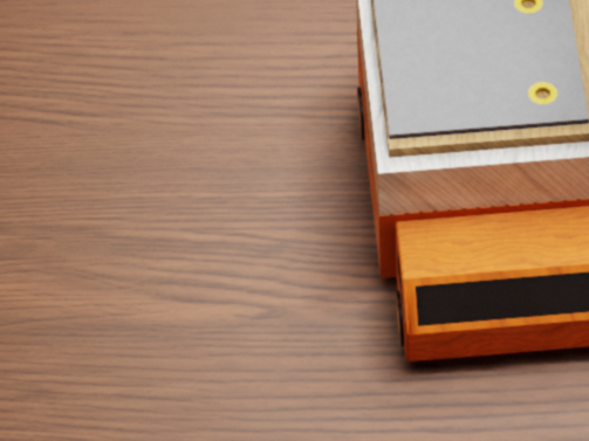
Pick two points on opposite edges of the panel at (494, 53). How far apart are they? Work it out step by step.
True span ≈ 12.4 cm
Opposite edges: (380, 62), (577, 47)
Apparent span = √((577 - 380)² + (62 - 47)²) = 198 px
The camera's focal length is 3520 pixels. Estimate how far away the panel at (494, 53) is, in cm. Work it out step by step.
Distance from the camera = focal length · true span / apparent span = 3520 · 12.4 / 198 = 220.4 cm
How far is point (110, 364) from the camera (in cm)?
221.6
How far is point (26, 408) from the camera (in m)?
2.193
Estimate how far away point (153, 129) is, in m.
2.344
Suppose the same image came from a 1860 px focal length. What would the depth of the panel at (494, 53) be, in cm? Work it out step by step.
Distance from the camera = focal length · true span / apparent span = 1860 · 12.4 / 198 = 116.5 cm
